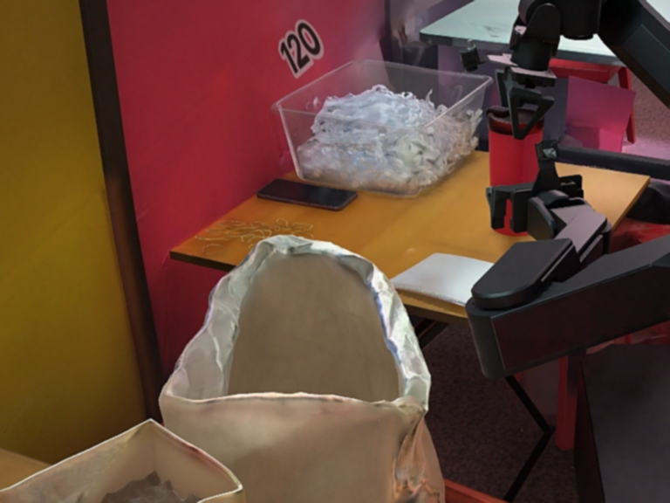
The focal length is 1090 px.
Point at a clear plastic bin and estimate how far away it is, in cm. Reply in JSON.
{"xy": [380, 168], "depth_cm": 183.4}
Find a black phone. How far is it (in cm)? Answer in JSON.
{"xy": [341, 196], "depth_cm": 185.3}
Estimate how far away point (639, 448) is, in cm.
169.0
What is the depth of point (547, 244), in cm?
134.3
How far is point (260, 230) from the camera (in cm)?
173.9
